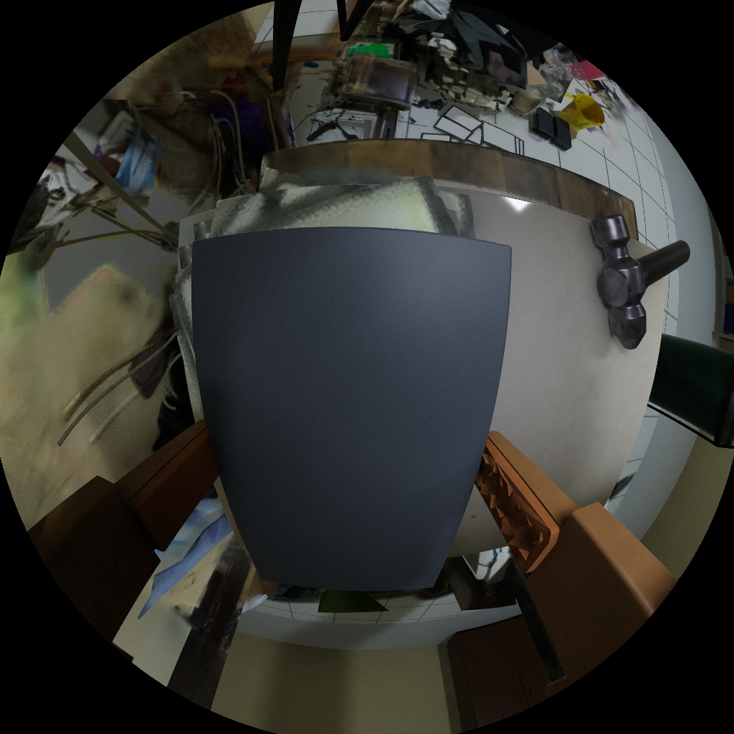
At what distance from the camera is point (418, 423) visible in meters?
0.05

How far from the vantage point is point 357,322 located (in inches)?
1.87

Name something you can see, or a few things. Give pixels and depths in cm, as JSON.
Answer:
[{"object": "grey ball peen hammer", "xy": [611, 233], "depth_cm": 8.7}, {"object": "white panel", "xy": [507, 143], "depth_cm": 55.4}, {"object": "rectangular panel", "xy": [398, 399], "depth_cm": 5.1}]

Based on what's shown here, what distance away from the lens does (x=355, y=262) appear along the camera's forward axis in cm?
4.5

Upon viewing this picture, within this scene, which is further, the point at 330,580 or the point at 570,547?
the point at 330,580

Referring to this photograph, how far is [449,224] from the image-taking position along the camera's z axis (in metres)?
0.09

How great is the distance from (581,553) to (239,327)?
0.07 metres

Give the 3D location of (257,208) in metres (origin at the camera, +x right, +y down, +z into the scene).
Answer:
(-0.045, -0.065, 0.087)

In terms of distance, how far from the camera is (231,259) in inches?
1.72

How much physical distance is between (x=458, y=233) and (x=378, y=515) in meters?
0.10

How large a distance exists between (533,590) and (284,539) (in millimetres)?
66

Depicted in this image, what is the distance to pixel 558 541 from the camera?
27 millimetres

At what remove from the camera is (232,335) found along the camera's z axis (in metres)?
0.05

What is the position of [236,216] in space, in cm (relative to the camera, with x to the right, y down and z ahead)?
(-5.5, -6.3, 8.8)

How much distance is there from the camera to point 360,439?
0.176ft

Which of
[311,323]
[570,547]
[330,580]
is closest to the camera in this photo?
[570,547]

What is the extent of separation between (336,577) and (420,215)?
13.3 cm

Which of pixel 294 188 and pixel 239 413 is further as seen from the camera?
pixel 294 188
